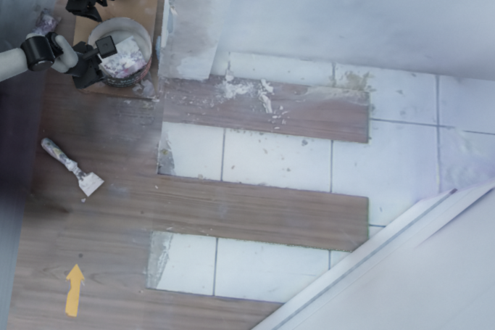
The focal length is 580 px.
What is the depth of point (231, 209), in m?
1.557
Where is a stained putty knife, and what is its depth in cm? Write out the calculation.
Position in the image: (90, 181)
Opposite edges: (44, 137), (96, 189)
Apparent size = √((96 − 44)² + (189 − 137)²) = 74 px
Real size ≈ 19.5 cm
Distance = focal length × real size ÷ apparent size = 580 × 19.5 ÷ 74 = 152.8 cm
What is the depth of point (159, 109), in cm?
160.6
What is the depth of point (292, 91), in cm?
163.8
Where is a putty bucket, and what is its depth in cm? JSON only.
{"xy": [120, 28], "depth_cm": 162.5}
